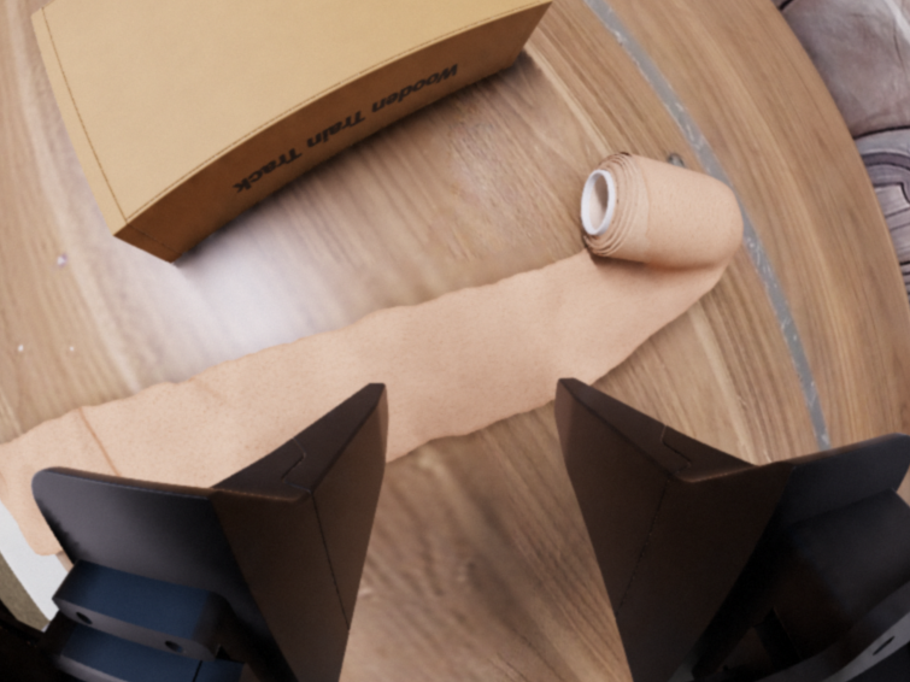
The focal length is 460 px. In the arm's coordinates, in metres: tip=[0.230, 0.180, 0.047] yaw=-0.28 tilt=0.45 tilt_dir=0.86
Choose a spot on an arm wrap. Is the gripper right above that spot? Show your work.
Arm wrap: at (622, 183)
Where the gripper would land: (413, 374)
Offset right in the picture ≈ 0.089 m
Offset up in the picture ≈ 0.084 m
Picture right, in the arm's axes = (cos(yaw), sin(yaw)) = (cos(-0.28), sin(-0.28)) = (0.961, -0.276)
Picture up, in the arm's axes = (-sin(yaw), cos(yaw)) = (0.276, 0.961)
Move = offset right × picture right + offset up × picture up = 0.089 × (0.961, -0.276) + 0.084 × (0.276, 0.961) = (0.109, 0.056) m
New position = tip + move = (0.230, 0.180) + (0.109, 0.056) = (0.339, 0.236) m
Distance to move = √(0.109² + 0.056²) = 0.123 m
Lined up (within 0.02 m)? 0.123 ≥ 0.02, so no
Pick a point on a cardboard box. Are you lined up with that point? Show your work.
Cardboard box: at (381, 5)
Where the gripper would land: (413, 374)
Offset right in the picture ≈ -0.020 m
Offset up in the picture ≈ 0.152 m
Picture right, in the arm's axes = (cos(yaw), sin(yaw)) = (cos(-0.28), sin(-0.28)) = (0.961, -0.276)
Picture up, in the arm's axes = (-sin(yaw), cos(yaw)) = (0.276, 0.961)
Move = offset right × picture right + offset up × picture up = -0.020 × (0.961, -0.276) + 0.152 × (0.276, 0.961) = (0.023, 0.152) m
New position = tip + move = (0.230, 0.180) + (0.023, 0.152) = (0.253, 0.332) m
Distance to move = √(0.023² + 0.152²) = 0.154 m
Lined up (within 0.02 m)? 0.154 ≥ 0.02, so no
